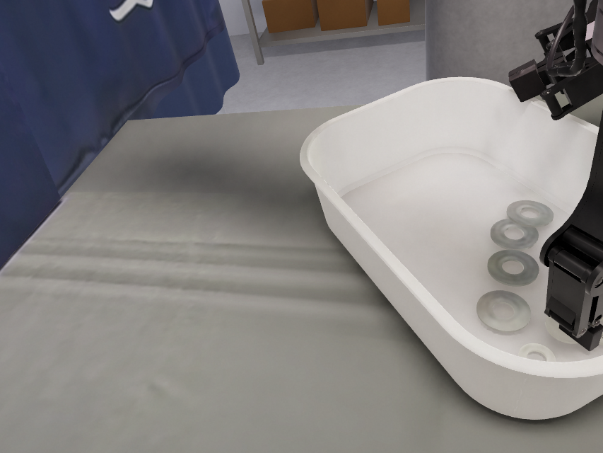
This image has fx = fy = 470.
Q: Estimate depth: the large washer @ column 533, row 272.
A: 11.3 inches
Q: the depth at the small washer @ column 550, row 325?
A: 10.3 inches
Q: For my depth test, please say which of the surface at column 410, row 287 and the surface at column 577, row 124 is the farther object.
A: the surface at column 577, row 124
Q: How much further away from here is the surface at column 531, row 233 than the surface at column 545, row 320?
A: 1.7 inches
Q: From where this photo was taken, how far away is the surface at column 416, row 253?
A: 12.7 inches
